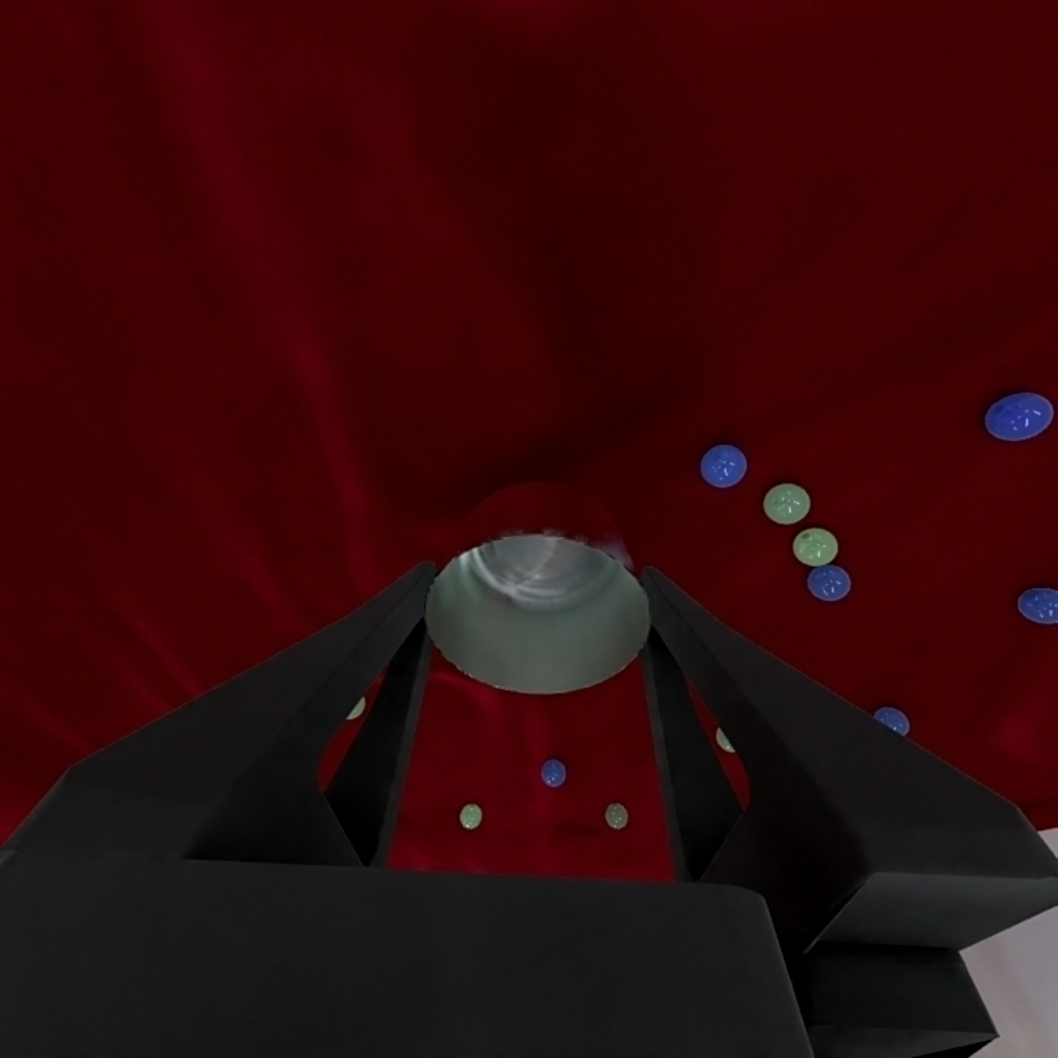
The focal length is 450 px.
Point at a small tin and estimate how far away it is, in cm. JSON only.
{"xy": [539, 606], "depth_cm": 14.0}
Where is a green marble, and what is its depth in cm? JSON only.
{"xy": [795, 500], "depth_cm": 14.5}
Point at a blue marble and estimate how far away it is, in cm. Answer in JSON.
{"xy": [823, 580], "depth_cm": 16.7}
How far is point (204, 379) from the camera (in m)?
0.140
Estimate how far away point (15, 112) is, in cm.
10.5
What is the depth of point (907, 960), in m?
0.050
